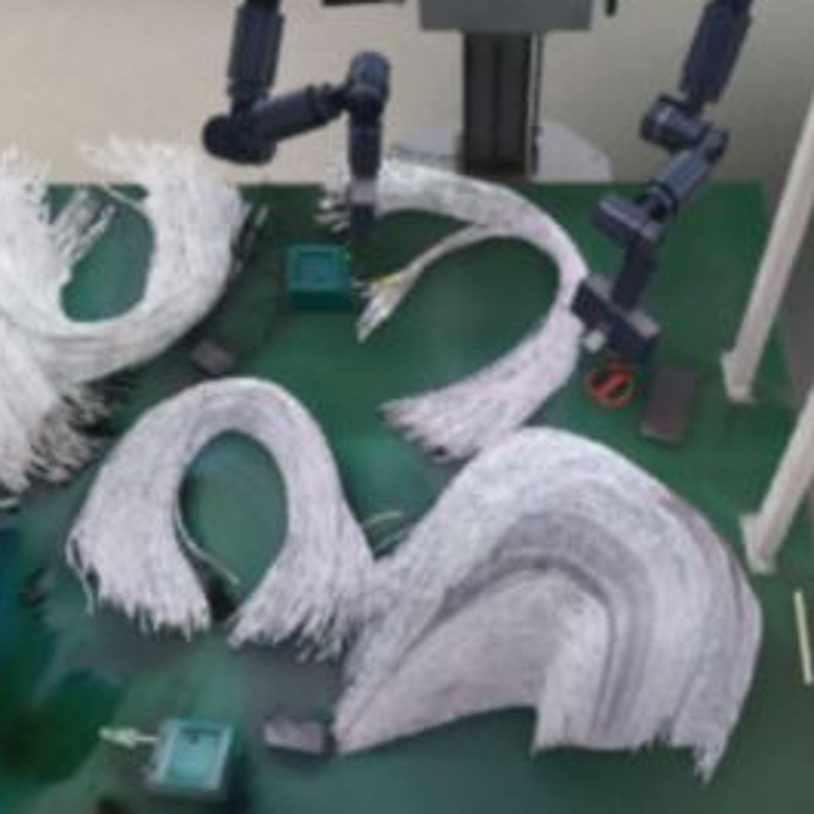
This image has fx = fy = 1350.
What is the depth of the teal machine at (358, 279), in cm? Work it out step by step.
True size ≈ 19.6 cm
Opposite edges: (288, 279), (398, 279)
Size in pixels = 398 − 288 = 110 px
Depth = focal length × true size ÷ size in pixels = 1350 × 19.6 ÷ 110 = 240.5 cm
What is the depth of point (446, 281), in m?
2.488
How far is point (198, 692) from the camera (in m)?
2.077
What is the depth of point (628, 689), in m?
1.854
